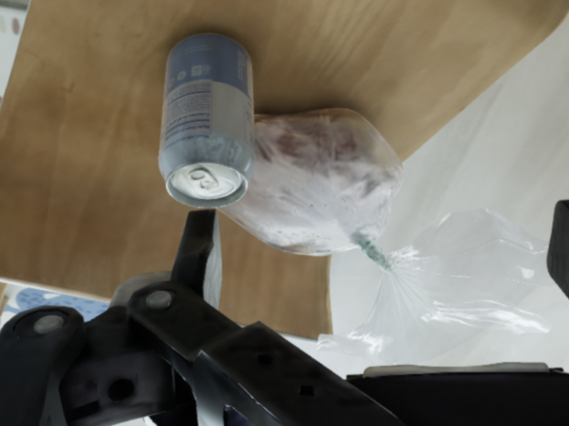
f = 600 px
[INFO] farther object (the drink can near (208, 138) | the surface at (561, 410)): drink can near (208, 138)
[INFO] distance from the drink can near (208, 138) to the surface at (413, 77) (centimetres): 19.5
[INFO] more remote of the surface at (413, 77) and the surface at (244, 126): surface at (413, 77)
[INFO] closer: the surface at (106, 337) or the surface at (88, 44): surface at (106, 337)
